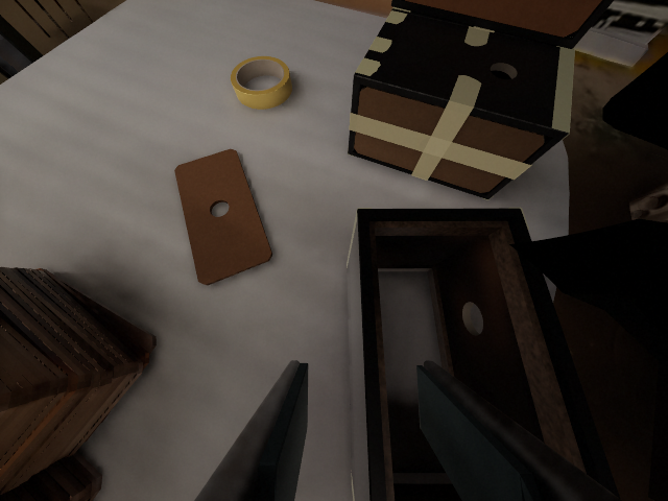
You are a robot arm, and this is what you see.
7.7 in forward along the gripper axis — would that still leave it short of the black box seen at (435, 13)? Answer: No.
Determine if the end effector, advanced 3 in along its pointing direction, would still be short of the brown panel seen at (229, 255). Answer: Yes.
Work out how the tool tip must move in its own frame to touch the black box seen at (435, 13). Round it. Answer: 4 in right / 14 in up / 5 in forward.
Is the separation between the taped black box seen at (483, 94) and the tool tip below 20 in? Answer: Yes.
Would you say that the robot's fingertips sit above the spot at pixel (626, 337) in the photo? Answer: No.
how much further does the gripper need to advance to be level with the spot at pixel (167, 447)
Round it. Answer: 6 in.
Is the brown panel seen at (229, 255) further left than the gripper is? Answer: Yes.
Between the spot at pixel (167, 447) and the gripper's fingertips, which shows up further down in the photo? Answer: The spot at pixel (167, 447).
